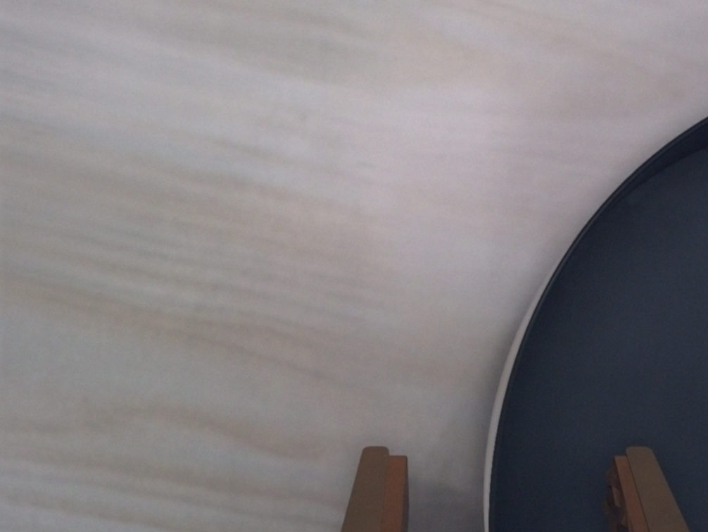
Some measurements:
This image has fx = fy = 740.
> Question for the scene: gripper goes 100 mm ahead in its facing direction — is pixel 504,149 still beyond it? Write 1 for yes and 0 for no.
0
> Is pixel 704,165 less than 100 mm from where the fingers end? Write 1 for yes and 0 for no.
1
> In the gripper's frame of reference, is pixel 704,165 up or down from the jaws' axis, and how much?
Up: 36 mm.
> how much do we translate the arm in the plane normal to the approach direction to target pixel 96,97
Left: 84 mm / up: 47 mm.
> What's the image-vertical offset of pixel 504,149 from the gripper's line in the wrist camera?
Up: 38 mm.
